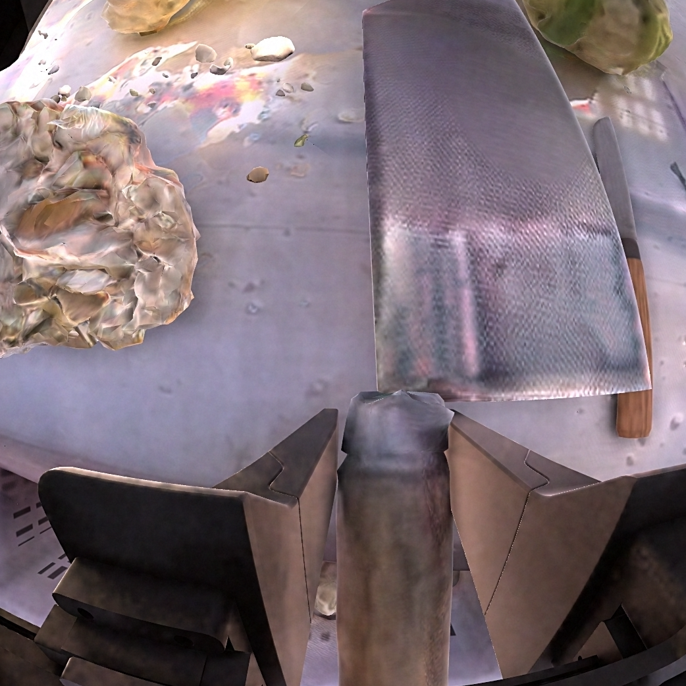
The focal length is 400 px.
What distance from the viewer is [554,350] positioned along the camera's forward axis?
10.8 cm

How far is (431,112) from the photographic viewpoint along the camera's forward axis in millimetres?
122

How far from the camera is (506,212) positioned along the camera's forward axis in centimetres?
11.5

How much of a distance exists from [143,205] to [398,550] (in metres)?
0.14

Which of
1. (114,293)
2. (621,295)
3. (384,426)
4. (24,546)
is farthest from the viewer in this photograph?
(24,546)

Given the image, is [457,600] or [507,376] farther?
[457,600]

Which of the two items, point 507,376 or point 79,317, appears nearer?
point 507,376

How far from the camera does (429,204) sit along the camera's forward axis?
114 millimetres

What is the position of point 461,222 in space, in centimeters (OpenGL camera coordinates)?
(3.6, 3.7, -11.4)

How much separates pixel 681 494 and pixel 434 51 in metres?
0.17

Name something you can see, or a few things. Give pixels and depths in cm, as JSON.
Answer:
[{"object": "cleaver", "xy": [447, 216], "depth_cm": 11.4}]

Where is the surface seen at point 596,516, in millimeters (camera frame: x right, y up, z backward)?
(32, -23, -41)

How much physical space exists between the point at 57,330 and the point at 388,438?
132 mm

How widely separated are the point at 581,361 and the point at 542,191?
0.06 meters

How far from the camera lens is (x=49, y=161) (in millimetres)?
115

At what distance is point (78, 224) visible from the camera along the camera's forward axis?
0.12 metres

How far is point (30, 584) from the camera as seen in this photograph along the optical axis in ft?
0.88

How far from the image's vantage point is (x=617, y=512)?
37mm
